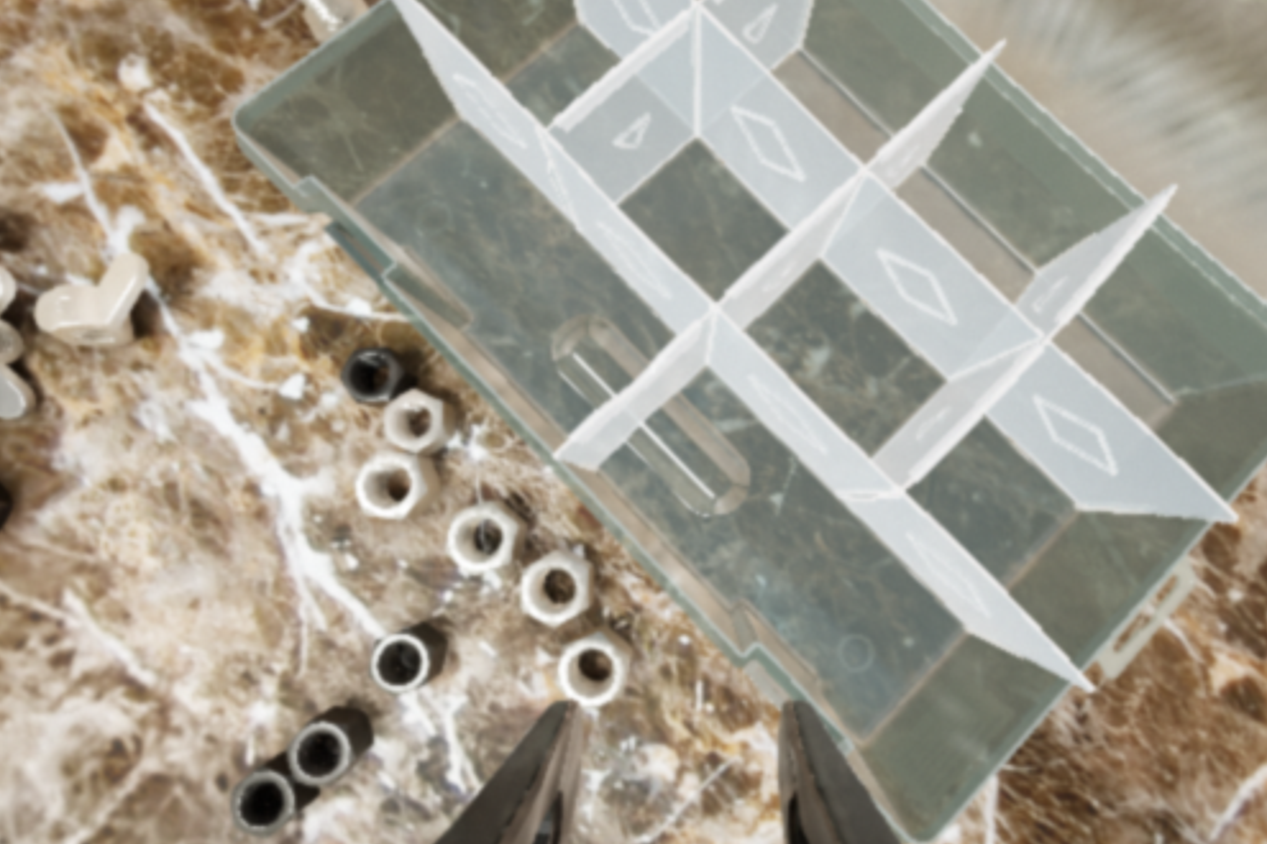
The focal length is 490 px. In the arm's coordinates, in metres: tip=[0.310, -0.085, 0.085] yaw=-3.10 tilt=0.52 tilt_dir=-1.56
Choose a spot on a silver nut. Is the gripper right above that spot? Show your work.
Silver nut: at (572, 563)
Going straight down, the gripper lands at: (683, 616)
Gap right in the image: about -0.041 m
Gap up in the image: about 0.020 m
Image right, in the arm's axes = (cos(yaw), sin(yaw)) = (cos(-3.10), sin(-3.10)) = (-0.999, -0.042)
Image up, in the arm's axes = (-sin(yaw), cos(yaw)) = (0.042, -0.999)
Move = gap right * image right + gap up * image up = -0.041 * (-0.999, -0.042) + 0.020 * (0.042, -0.999) = (0.042, -0.018) m
Target = tip + move = (0.310, -0.085) + (0.042, -0.018) = (0.352, -0.103) m
Distance to move = sqrt(0.042^2 + (-0.018)^2) = 0.046 m
Lined up (within 0.02 m)? 0.046 >= 0.02, so no
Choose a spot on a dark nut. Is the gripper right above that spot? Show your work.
Dark nut: at (313, 753)
Going straight down, the gripper lands at: (683, 616)
Gap right in the image: about -0.126 m
Gap up in the image: about -0.049 m
Image right, in the arm's axes = (cos(yaw), sin(yaw)) = (cos(-3.10), sin(-3.10)) = (-0.999, -0.042)
Image up, in the arm's axes = (-sin(yaw), cos(yaw)) = (0.042, -0.999)
Move = gap right * image right + gap up * image up = -0.126 * (-0.999, -0.042) + (-0.049) * (0.042, -0.999) = (0.124, 0.054) m
Target = tip + move = (0.310, -0.085) + (0.124, 0.054) = (0.434, -0.031) m
Distance to move = sqrt(0.124^2 + 0.054^2) = 0.135 m
Lined up (within 0.02 m)? 0.135 >= 0.02, so no
